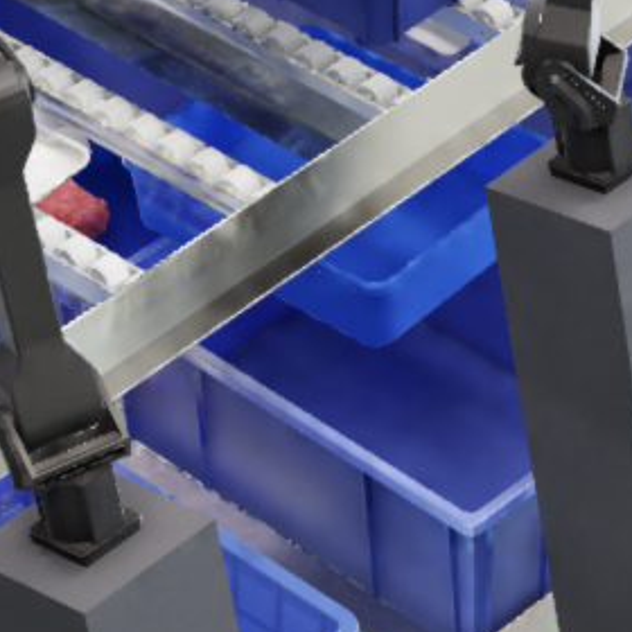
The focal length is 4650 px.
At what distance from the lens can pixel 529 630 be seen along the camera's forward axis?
14.175 ft

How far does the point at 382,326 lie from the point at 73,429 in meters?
0.860

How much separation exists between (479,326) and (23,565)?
1.132 metres

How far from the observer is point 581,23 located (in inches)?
148.69

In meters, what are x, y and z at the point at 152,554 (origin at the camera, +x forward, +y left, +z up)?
(3.525, 0.124, -0.181)

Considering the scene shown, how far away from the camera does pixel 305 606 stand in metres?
4.203

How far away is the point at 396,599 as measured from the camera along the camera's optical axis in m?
4.334

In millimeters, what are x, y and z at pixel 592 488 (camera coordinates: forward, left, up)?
(3998, -237, -148)

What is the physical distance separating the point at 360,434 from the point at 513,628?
0.319m

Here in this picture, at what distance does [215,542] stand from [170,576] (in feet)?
0.162

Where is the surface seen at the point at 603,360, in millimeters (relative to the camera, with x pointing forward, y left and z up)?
(3894, -241, -37)

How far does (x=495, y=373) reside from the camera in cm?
458.8

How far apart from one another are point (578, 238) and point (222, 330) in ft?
2.698

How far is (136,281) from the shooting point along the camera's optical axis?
3.801 metres

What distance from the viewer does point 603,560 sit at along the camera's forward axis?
4040mm

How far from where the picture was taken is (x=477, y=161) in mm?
4508

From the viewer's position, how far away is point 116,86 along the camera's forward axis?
190.90 inches
